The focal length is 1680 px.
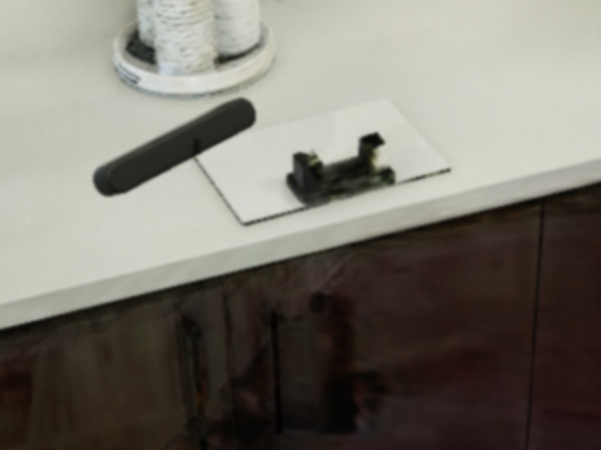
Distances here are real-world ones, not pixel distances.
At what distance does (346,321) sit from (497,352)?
0.26 meters

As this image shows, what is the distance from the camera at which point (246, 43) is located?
8.071 ft

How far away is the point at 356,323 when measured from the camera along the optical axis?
2250mm

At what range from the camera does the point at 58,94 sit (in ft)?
7.92

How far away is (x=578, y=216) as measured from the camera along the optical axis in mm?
2291

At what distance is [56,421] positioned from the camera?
7.073 feet

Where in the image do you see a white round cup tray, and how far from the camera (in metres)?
(254, 64), 2.402 metres

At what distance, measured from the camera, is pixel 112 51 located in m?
2.51

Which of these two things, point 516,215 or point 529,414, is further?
point 529,414

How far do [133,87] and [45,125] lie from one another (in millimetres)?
150

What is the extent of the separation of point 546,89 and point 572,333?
1.145 ft

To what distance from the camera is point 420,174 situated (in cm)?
219.8

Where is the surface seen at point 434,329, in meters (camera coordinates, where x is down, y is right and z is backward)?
(0.144, 0.184, -2.308)

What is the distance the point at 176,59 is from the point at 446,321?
53.0cm

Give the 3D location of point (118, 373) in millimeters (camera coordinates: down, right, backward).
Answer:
(192, -234, -2151)

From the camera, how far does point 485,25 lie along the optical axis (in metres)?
2.54
